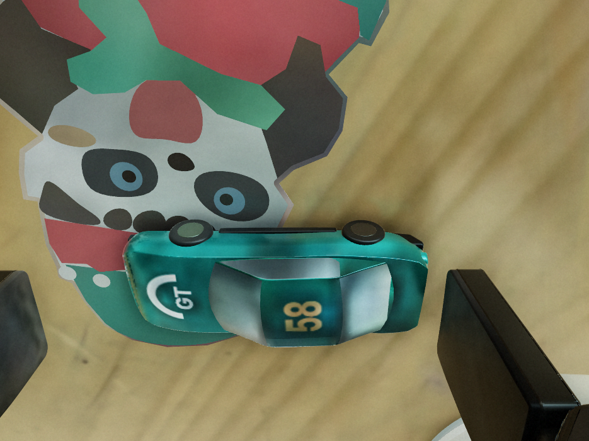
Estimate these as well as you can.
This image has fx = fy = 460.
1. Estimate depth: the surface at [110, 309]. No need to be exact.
about 5 inches
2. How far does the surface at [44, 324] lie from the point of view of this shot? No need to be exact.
about 5 inches
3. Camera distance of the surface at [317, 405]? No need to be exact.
about 6 inches
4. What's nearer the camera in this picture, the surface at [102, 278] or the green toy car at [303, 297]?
the green toy car at [303, 297]
